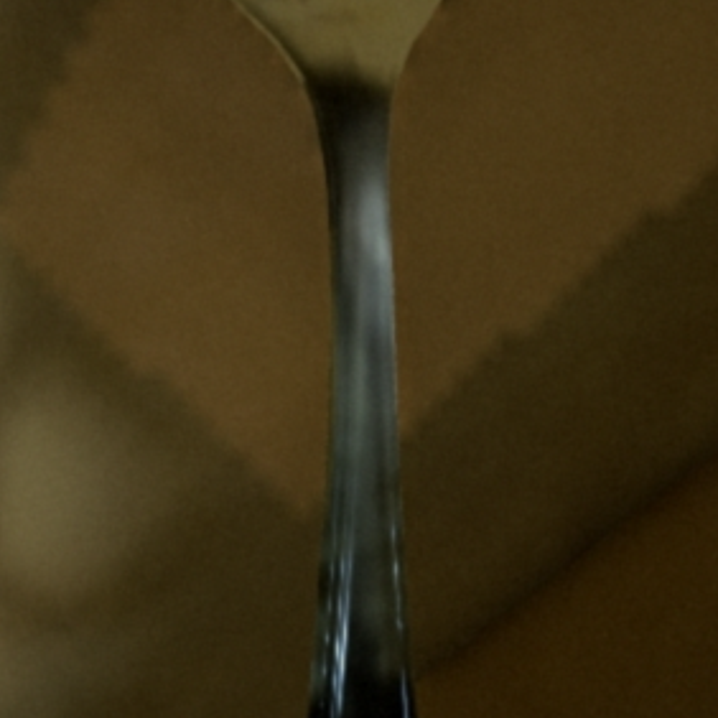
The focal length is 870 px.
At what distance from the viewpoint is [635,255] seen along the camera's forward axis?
19.5 centimetres

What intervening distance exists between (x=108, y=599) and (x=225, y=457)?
5.1 centimetres

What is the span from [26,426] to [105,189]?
0.205 feet

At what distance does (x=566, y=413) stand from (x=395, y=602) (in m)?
0.122

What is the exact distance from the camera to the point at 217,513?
0.708 ft

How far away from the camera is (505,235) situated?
19.5cm

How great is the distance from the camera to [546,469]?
0.210 m

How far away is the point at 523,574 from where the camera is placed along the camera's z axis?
0.715ft

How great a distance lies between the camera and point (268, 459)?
0.693 ft

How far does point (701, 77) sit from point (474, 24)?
4.9cm

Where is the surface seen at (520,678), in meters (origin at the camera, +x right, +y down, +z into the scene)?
(0.036, 0.071, 0.197)

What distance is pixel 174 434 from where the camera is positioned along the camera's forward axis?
210mm

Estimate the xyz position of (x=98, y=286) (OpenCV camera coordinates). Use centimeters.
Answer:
(-6.2, -1.7, 20.0)

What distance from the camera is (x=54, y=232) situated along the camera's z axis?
0.197 meters

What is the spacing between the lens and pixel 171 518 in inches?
8.52

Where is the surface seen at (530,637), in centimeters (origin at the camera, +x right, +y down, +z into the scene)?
(4.0, 6.5, 20.6)
